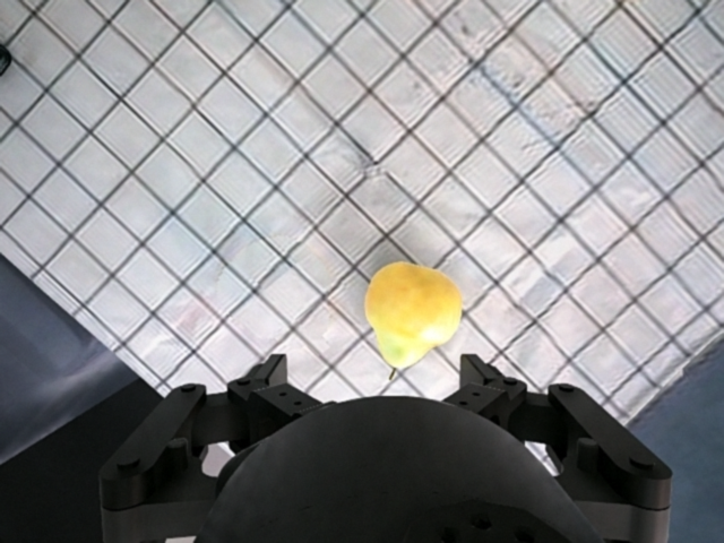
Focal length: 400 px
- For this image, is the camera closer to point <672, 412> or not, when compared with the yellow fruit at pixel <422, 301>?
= No.
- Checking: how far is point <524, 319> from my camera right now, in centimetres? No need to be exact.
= 35
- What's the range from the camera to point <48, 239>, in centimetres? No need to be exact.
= 34
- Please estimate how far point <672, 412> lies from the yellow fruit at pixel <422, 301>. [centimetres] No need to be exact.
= 27
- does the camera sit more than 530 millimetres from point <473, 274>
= No.
